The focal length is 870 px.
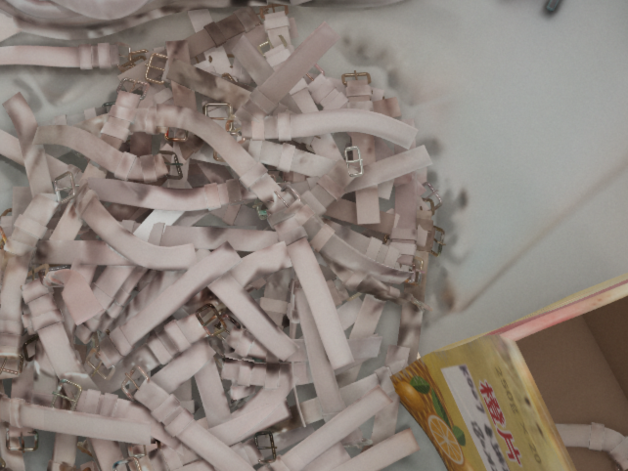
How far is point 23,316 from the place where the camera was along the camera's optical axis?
0.71 meters

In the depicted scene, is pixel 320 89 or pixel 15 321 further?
pixel 320 89

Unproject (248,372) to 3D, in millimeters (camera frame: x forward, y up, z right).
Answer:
(726, -115, -54)

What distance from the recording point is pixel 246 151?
0.74 m

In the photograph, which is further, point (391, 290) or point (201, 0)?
point (201, 0)

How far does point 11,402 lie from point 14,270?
0.11 meters

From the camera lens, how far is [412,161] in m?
0.77

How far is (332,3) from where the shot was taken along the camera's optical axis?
826 mm

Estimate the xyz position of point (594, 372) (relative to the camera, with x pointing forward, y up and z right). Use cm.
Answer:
(78.1, -12.3, 25.1)

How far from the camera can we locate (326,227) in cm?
71.9

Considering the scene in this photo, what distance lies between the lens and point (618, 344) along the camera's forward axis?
0.76 m

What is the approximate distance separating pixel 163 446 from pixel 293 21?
408 millimetres

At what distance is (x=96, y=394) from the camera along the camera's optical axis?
702 mm

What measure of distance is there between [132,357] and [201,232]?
0.388 feet

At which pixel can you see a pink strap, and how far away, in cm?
(346, 420), 71.9 cm

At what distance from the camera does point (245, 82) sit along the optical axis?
81.6 centimetres

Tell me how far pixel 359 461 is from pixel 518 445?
19.4 centimetres
